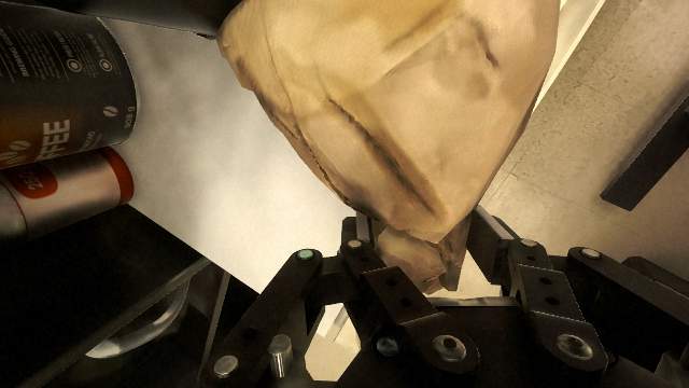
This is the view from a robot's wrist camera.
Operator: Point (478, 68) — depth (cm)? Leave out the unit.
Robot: 10.6
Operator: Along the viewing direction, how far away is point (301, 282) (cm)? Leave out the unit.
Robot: 10.0
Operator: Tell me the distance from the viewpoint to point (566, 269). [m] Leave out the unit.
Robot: 0.109
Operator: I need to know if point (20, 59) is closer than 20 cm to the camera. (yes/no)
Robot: no
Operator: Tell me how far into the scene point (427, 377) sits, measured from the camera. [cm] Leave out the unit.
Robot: 6.3
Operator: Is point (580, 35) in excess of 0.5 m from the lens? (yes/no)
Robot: no
